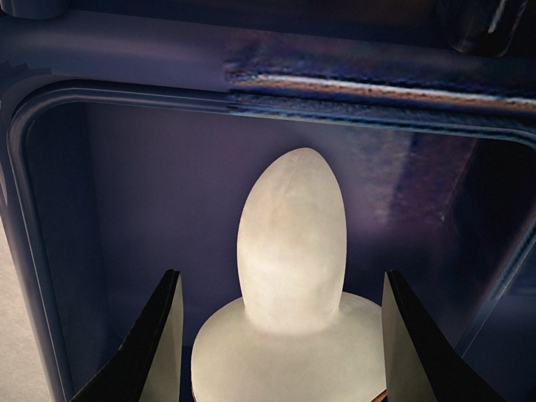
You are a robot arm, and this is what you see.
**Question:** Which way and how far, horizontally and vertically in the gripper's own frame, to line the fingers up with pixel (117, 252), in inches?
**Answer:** To center pixel (117, 252) on the tool axis, the gripper moves 1.8 inches to the left and 0.6 inches down.

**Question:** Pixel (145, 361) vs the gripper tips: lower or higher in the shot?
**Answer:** In the shot, pixel (145, 361) appears lower than the gripper tips.

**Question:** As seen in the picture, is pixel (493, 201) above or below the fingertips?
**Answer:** Pixel (493, 201) appears above the fingertips in the picture.

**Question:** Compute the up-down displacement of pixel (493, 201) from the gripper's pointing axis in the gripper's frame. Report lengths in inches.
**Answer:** In end-effector coordinates, the vertical delta from the gripper's pointing axis to pixel (493, 201) is 0.7 inches up.

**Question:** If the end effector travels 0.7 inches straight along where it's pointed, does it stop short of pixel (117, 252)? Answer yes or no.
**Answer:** yes

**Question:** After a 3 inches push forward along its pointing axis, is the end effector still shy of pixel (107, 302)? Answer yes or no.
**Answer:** no

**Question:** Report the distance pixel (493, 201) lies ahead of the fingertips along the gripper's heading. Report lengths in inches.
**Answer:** Measured along the approach axis, the fingertips are short of pixel (493, 201) by 0.3 inches.

